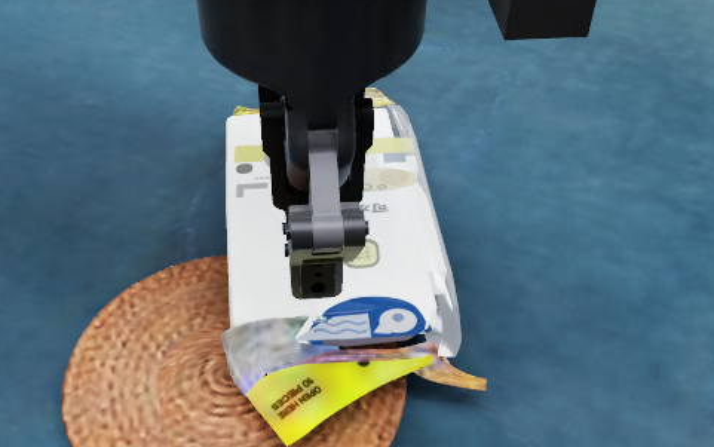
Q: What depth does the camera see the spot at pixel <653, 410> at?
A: approx. 42.1 cm
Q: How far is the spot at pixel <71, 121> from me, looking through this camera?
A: approx. 56.8 cm
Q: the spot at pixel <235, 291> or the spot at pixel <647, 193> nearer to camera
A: the spot at pixel <235, 291>
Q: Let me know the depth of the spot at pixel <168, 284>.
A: approx. 46.4 cm
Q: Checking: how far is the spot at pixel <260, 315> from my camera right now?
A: approx. 41.3 cm
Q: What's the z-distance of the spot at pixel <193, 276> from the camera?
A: approx. 46.8 cm
